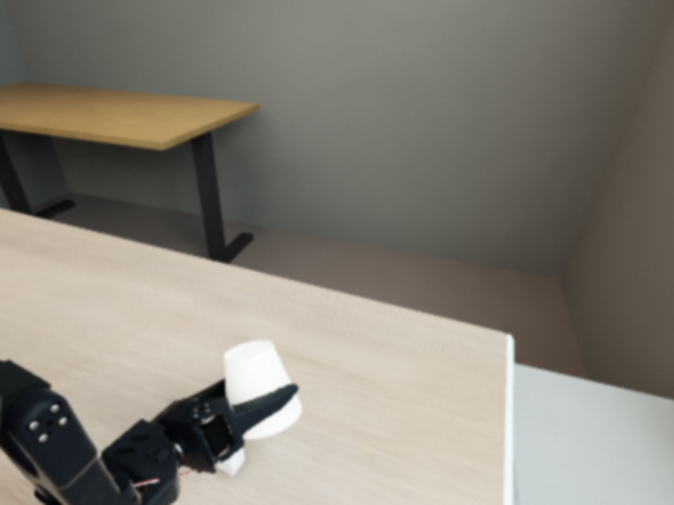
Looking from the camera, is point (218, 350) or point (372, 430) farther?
point (218, 350)

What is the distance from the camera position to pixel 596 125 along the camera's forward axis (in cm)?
176.2

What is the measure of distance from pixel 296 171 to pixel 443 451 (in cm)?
197.9

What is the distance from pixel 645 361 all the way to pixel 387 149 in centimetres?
136.6

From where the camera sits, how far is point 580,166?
1.845 metres

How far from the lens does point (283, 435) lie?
41.2 centimetres

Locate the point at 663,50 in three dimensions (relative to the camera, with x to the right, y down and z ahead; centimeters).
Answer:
(115.7, -70.7, 154.3)

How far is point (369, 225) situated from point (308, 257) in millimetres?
389

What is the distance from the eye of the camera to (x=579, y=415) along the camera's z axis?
70.0 cm

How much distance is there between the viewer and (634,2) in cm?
156.2

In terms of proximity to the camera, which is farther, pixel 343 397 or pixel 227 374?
pixel 343 397

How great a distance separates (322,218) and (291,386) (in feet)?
6.599

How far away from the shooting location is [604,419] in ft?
2.278

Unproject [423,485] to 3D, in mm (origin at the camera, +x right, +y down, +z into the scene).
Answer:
(82, 226, 373)

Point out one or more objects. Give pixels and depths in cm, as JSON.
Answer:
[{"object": "white container", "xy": [243, 365], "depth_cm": 34.4}]

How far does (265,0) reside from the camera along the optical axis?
1.902 metres

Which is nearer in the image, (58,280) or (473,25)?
(58,280)

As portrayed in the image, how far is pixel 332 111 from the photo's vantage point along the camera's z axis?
204.3cm
